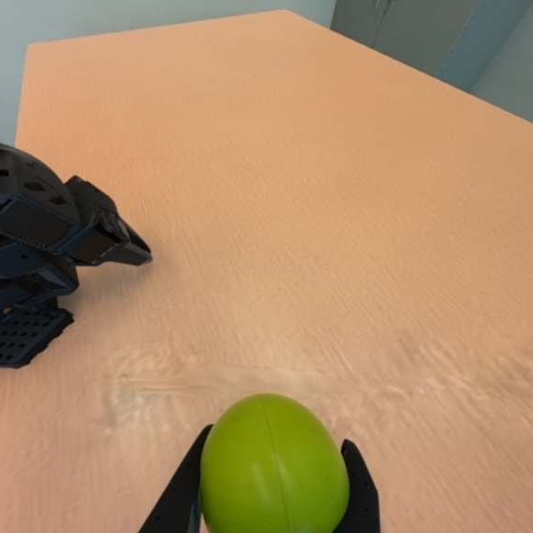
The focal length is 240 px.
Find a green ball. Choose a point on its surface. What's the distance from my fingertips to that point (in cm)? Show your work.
Where the fingertips would meet: pixel (241, 427), depth ≈ 12.6 cm
Green ball: pixel (263, 482), depth ≈ 8.0 cm
Ahead = object depth - fingertip depth = 8.0 - 12.6 = -4.6 cm
Right of the fingertips ≈ 0.6 cm
Down from the fingertips ≈ -1.3 cm
Straight-line distance = √(ahead² + right² + down²) = √((-4.6)² + 0.6² + (-1.3)²) = 4.8 cm
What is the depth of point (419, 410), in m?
0.19
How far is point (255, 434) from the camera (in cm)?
9.0
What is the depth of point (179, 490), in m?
0.09
